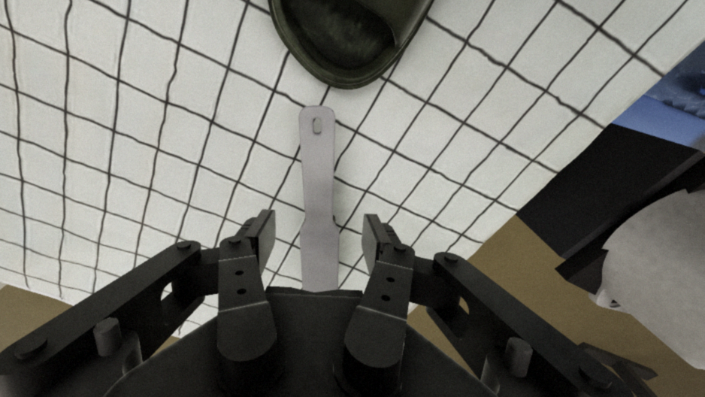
Estimate the sideways and vertical offset of the spot at pixel (421, 12) from the gripper's line of sight.
62 mm to the right, then 124 mm up

Is the tool tip left of the spot at pixel (597, 268)?
yes

Determine the axial distance between the fingertips and the grey brush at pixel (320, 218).
73 mm

Which vertical adjustment, up or down in the camera picture, aims the jaws straight at the spot at pixel (597, 268)?
down

With 40 mm more along my pointing direction, would I still be short of the spot at pixel (308, 177)?
yes

How far forward is the spot at pixel (421, 12), measured from the fingertips along where the gripper points?
47 mm

How far must the end effector travel sideways and vertically to aim directly at the spot at pixel (308, 177)?
9 mm to the left, then 16 mm up

